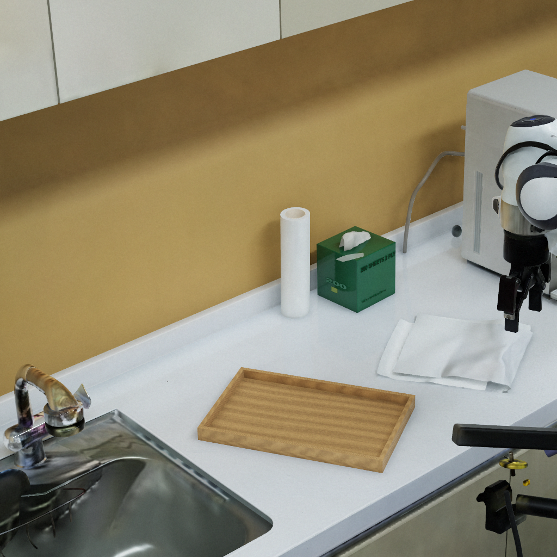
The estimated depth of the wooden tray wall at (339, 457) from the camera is 2.34 metres.
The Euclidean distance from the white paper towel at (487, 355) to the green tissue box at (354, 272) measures 0.32 metres.
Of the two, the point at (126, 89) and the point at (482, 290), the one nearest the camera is the point at (126, 89).
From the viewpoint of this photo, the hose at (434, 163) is 2.96 metres away.
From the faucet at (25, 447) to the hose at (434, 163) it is 1.09 metres.
